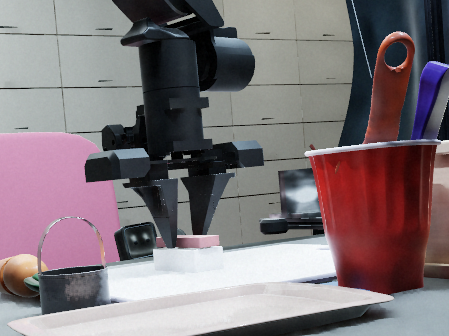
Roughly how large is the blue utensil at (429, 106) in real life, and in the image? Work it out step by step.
Physical span: about 5.5 cm
Edge pixels: (421, 139), (440, 63)
Span in the image = sqrt((440 - 421)^2 + (139 - 63)^2) = 78 px
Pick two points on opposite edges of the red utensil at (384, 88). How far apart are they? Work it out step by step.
Physical span: about 2.3 cm
Edge pixels: (373, 86), (405, 92)
Span in the image = sqrt((405 - 373)^2 + (92 - 86)^2) = 33 px
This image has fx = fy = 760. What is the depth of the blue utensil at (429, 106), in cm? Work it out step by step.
Depth = focal length * physical span / span in the image = 760 * 5.5 / 78 = 53.6 cm
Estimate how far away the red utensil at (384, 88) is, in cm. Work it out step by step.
Depth = focal length * physical span / span in the image = 760 * 2.3 / 33 = 53.0 cm
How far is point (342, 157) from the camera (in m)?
0.542
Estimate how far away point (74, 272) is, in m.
0.620
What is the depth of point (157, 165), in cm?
72.3
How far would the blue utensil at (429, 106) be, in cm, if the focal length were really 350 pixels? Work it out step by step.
Depth = focal length * physical span / span in the image = 350 * 5.5 / 78 = 24.7 cm
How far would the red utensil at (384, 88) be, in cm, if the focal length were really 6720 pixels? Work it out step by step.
Depth = focal length * physical span / span in the image = 6720 * 2.3 / 33 = 468.4 cm
